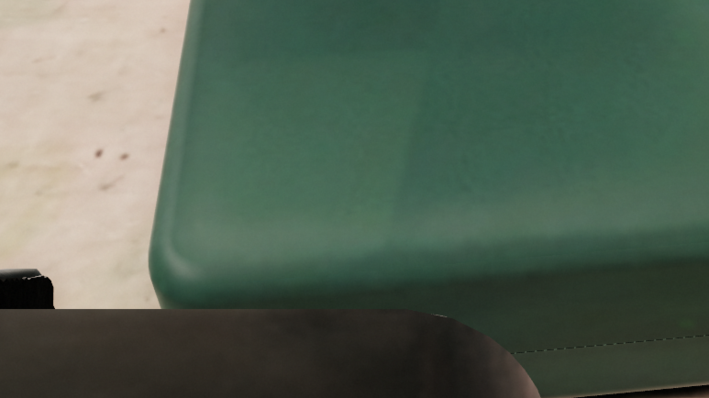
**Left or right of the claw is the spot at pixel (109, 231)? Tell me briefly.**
From what I can see, left.

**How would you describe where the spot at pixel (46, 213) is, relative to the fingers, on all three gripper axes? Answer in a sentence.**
I'd say 5.7 centimetres to the left, 0.4 centimetres up and 2.6 centimetres forward.

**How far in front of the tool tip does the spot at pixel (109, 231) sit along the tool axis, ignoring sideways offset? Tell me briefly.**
Estimated 2.3 centimetres.

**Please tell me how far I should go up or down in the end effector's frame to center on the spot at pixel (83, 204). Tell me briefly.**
The spot at pixel (83, 204) is 0.5 centimetres up.

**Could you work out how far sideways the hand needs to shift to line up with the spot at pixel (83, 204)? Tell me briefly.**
Something like 5.2 centimetres to the left.

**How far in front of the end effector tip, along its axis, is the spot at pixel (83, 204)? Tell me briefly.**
2.7 centimetres more.

